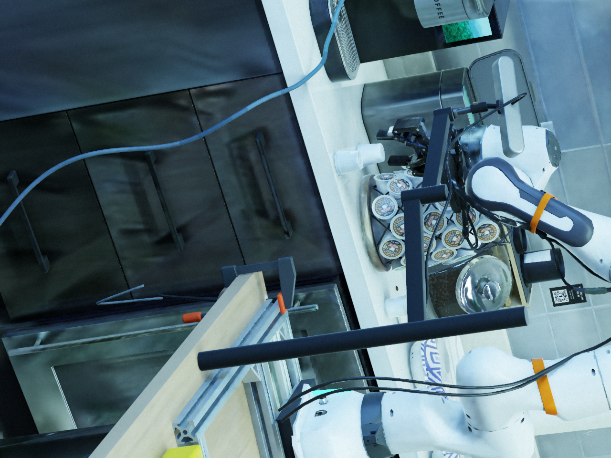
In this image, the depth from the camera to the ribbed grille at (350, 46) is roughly 14.9 feet.
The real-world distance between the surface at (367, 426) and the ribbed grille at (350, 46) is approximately 2.7 feet.
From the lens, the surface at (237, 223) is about 15.0 feet away.
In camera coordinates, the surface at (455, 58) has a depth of 16.4 feet.
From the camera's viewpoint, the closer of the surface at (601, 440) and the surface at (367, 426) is the surface at (367, 426).
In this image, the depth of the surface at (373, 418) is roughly 13.5 feet.
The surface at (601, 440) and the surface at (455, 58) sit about 3.4 feet from each other.
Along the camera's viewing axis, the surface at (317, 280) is 15.1 feet out.
